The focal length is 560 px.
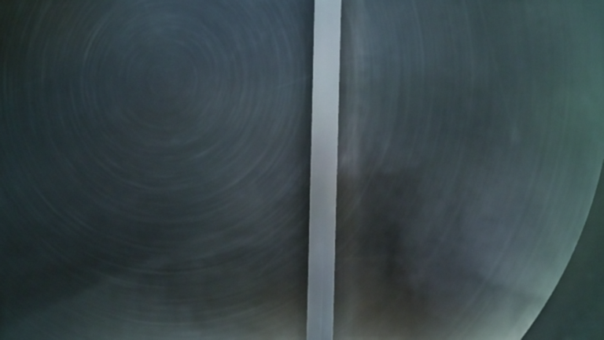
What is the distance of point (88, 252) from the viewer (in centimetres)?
13.5

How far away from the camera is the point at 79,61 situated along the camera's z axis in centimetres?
13.6

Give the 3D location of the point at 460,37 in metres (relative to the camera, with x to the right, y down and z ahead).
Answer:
(0.035, -0.029, 0.123)

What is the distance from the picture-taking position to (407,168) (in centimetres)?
12.4

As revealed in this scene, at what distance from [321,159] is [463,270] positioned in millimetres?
44

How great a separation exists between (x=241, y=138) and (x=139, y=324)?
0.167 ft

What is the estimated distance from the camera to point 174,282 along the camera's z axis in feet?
0.433

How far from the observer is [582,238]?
0.388 feet

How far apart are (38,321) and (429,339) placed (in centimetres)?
9.4

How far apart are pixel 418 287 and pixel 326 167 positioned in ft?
0.128

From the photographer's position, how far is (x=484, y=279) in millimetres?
121

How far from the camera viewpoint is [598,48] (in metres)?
0.118

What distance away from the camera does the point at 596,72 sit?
118 mm

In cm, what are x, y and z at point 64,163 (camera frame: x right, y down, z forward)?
(-5.8, -0.2, 13.6)
